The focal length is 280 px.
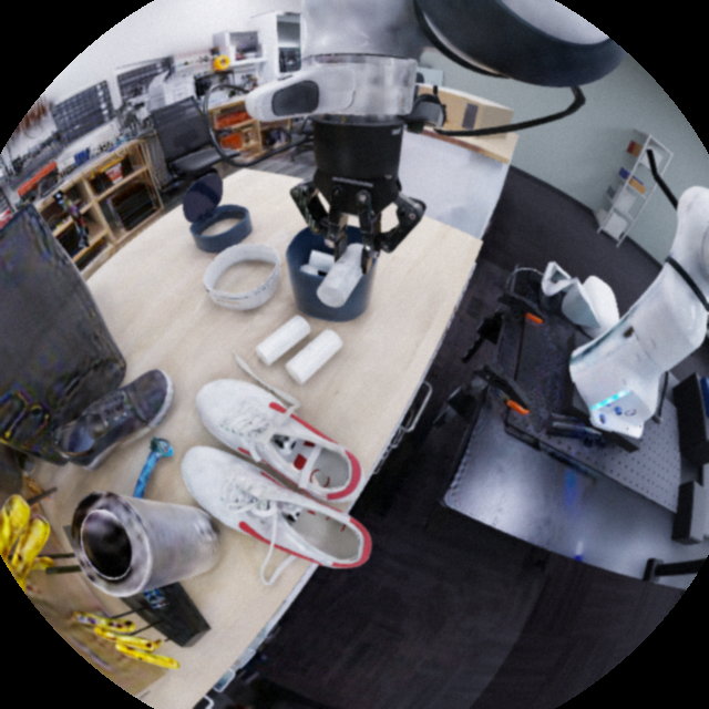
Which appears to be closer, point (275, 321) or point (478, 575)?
point (275, 321)

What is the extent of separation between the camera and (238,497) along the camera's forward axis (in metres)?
0.25

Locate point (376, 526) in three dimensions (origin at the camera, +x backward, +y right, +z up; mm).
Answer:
(-994, 88, -702)

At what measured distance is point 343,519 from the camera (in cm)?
23.9

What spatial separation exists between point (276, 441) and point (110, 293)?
550 mm

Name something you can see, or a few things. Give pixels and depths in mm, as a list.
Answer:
- white red shoe [314,533]: 265 mm
- silver metal cylinder [199,541]: 207 mm
- white ring [248,252]: 488 mm
- white cylinder [335,280]: 280 mm
- dark blue container lid [208,192]: 485 mm

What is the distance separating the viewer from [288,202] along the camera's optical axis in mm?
634

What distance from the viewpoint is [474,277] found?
1.80m

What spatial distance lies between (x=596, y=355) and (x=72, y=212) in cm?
86.2

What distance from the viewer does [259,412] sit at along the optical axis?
30.5 cm

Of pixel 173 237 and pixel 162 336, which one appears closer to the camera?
pixel 162 336

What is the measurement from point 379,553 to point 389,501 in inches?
9.07

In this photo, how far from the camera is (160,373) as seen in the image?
32.7 centimetres

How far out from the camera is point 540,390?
40.5 cm

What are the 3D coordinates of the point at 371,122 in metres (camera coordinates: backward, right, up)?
(-0.155, 0.012, 0.169)

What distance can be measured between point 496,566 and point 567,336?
1079mm

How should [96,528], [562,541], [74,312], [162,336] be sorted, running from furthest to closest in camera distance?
1. [162,336]
2. [562,541]
3. [74,312]
4. [96,528]

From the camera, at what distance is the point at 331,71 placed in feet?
0.36
